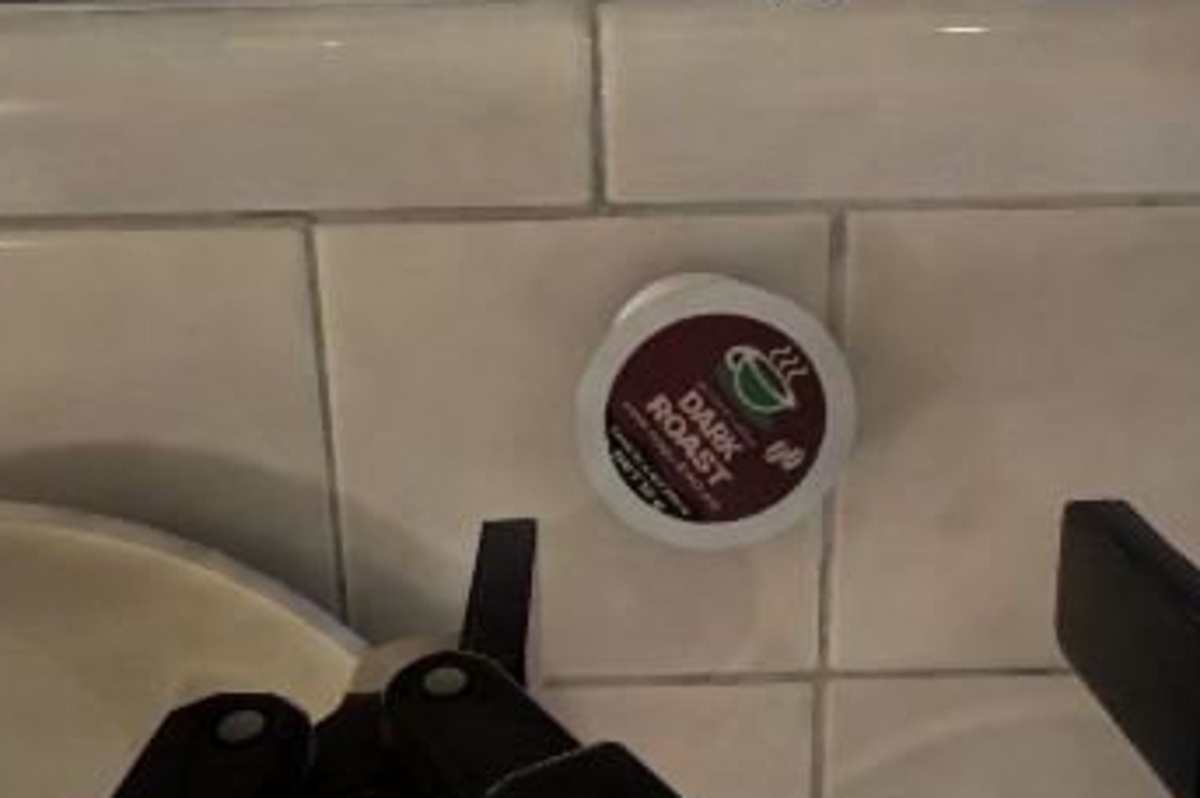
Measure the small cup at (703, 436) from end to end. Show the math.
Actual size ~ 5.1 cm
Opposite edges: (653, 538), (775, 294)
Apparent size = sqrt((775 - 653)**2 + (538 - 294)**2) = 273 px
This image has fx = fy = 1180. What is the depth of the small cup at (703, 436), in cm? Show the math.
Depth = focal length * actual size / apparent size = 1180 * 5.1 / 273 = 22.0 cm
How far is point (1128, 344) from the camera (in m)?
0.256
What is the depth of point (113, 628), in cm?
26.8
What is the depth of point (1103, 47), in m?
0.236
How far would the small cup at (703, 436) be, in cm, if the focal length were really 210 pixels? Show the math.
Depth = focal length * actual size / apparent size = 210 * 5.1 / 273 = 3.9 cm
